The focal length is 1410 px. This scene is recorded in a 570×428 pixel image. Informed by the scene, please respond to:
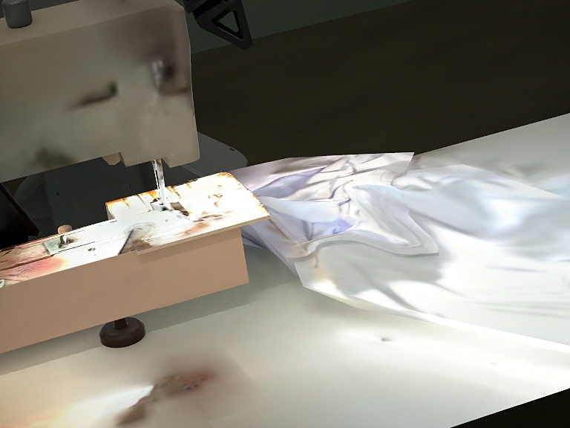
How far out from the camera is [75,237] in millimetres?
1490

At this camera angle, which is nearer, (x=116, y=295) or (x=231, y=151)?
(x=116, y=295)

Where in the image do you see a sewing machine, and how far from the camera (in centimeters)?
(126, 57), 137.2 centimeters

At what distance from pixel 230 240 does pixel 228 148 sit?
1.458m

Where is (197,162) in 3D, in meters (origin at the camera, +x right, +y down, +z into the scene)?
(-0.172, -0.102, 2.793)

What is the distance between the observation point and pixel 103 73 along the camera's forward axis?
4.483 ft

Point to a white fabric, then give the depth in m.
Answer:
(378,218), 1.546 m

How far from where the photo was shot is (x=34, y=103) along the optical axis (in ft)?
4.438

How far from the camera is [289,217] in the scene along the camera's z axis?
1.598m

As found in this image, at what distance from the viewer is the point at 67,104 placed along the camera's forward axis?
136.4 centimetres

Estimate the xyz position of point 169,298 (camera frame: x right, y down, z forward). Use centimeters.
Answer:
(-12.0, 8.8, 147.3)

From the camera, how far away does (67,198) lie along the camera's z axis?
2.585m

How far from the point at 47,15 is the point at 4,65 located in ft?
0.313

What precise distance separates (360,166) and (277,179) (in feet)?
0.333

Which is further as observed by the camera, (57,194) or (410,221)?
(57,194)

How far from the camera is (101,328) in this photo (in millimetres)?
1484

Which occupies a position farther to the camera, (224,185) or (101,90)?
(224,185)

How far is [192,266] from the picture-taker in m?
1.469

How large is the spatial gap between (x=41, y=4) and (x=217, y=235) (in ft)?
3.395
